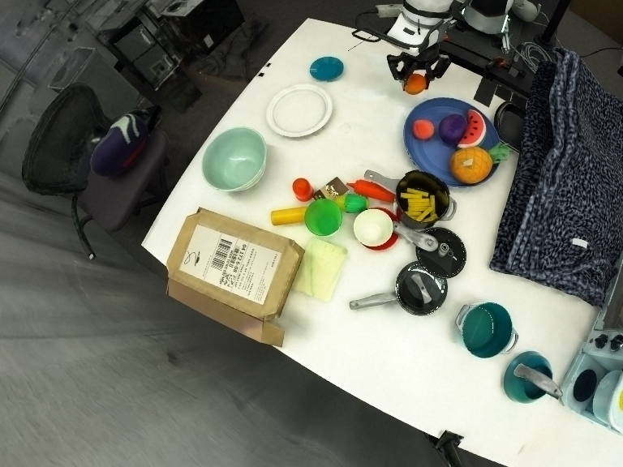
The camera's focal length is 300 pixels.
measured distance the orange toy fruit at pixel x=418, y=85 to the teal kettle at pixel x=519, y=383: 0.685 metres
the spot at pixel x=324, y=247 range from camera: 0.667 metres
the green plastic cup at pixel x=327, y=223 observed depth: 0.680 metres
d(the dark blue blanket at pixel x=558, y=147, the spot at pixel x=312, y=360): 0.687 metres
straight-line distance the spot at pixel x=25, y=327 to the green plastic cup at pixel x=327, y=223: 0.751 metres
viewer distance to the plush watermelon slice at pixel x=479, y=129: 0.607 metres
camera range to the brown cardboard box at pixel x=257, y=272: 0.567 metres
